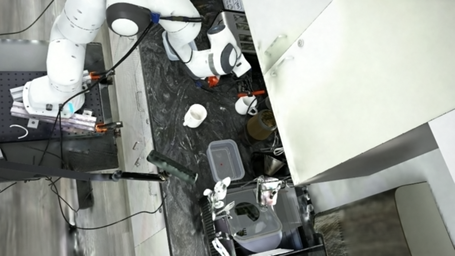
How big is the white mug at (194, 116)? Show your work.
Actual span ~ 11.1 cm
Edges: (188, 126), (202, 105)
Span in the image = sqrt((202 - 188)**2 + (126 - 105)**2) = 25 px
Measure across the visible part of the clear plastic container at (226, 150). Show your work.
Actual span ~ 13.7 cm
Edges: (209, 164), (240, 156)
Span in the image = sqrt((240 - 209)**2 + (164 - 156)**2) = 32 px
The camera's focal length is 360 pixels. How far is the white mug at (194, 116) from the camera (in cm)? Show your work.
Distance from the camera = focal length * actual span / span in the image = 360 * 11.1 / 25 = 159.8 cm
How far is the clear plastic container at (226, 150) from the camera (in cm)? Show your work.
Distance from the camera = focal length * actual span / span in the image = 360 * 13.7 / 32 = 154.1 cm
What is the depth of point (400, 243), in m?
0.92
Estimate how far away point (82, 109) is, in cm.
151.3
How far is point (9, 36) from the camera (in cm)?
232.4
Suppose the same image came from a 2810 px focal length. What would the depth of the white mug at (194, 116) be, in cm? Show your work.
Distance from the camera = focal length * actual span / span in the image = 2810 * 11.1 / 25 = 1247.6 cm
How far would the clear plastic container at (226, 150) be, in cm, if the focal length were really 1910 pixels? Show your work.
Distance from the camera = focal length * actual span / span in the image = 1910 * 13.7 / 32 = 817.7 cm
